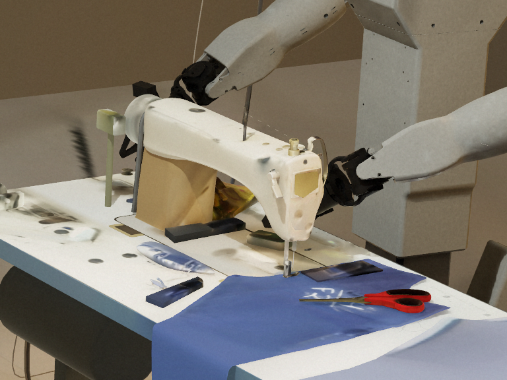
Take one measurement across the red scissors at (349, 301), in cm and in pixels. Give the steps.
Physical size ~ 21.5 cm
Opposite edges: (299, 301), (429, 301)
Size in pixels = 429 - 299 = 130 px
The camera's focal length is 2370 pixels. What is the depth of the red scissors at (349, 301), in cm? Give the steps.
Distance from the camera = focal length * physical size / size in pixels = 2370 * 21.5 / 130 = 392.0 cm
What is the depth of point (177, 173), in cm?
411.2
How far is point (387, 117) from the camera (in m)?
4.248
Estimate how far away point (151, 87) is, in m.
4.435
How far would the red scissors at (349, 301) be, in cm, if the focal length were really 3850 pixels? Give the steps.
Distance from the camera = focal length * physical size / size in pixels = 3850 * 21.5 / 130 = 636.7 cm
